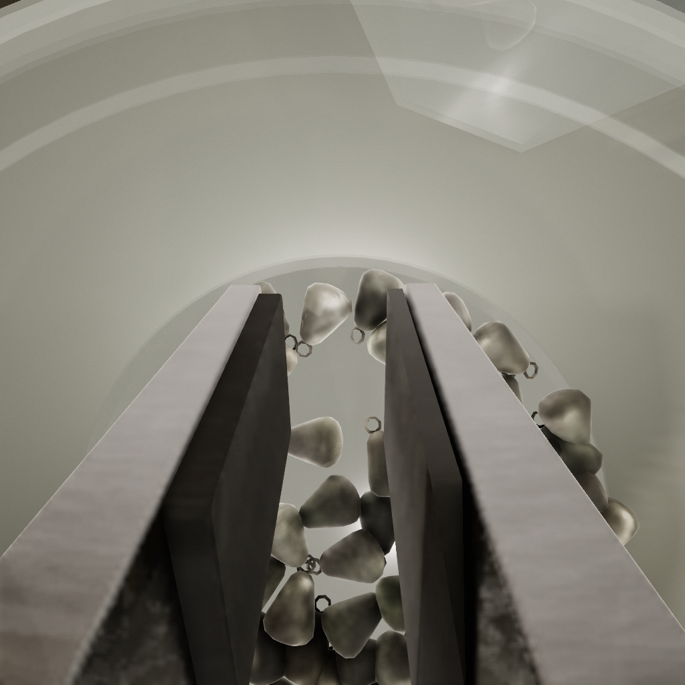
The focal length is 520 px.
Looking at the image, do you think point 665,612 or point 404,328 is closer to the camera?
point 665,612

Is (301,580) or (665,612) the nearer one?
(665,612)

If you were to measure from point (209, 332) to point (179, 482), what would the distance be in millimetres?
23

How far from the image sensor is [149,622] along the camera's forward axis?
0.099 ft

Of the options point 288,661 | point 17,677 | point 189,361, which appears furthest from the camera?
point 288,661

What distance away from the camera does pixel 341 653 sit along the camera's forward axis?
0.284ft

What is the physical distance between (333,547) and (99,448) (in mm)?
64

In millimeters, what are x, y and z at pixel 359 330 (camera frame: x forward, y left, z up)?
(96, -3, 2)

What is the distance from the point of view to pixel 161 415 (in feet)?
0.132

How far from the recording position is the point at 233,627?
0.038m

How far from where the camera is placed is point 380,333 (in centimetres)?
9.1

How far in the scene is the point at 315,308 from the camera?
9.0 cm

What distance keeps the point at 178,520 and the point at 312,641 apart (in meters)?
0.070

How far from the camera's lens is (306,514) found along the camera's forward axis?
9.1cm

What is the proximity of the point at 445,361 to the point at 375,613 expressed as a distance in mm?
61

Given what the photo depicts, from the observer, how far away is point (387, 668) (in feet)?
0.281

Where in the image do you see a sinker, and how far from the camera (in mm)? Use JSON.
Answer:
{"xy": [320, 437], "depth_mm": 88}

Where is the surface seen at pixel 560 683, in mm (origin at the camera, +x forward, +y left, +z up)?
(21, -9, -14)
